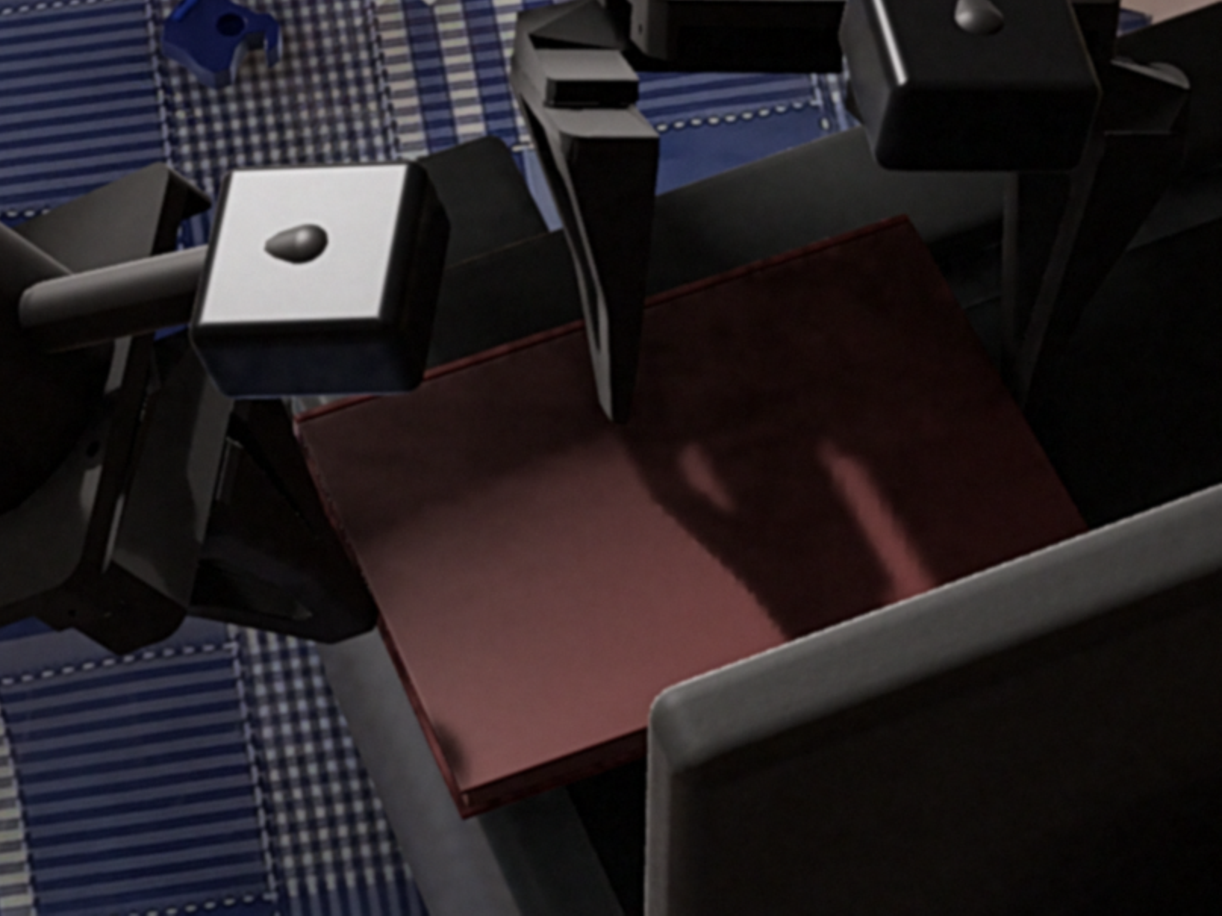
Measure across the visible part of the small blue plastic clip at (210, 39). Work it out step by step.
Real size ≈ 3.6 cm
Edge pixels: (162, 21), (277, 64)
Size in pixels = √((277 - 162)² + (64 - 21)²) = 123 px
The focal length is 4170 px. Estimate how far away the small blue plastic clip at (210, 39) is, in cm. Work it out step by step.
Distance = focal length · real size / size in pixels = 4170 · 3.6 / 123 = 122.0 cm
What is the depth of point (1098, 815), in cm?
76.9
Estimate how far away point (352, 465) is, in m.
0.919
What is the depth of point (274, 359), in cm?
78.0
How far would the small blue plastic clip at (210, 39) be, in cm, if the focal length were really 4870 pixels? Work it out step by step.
Distance = focal length · real size / size in pixels = 4870 · 3.6 / 123 = 142.5 cm
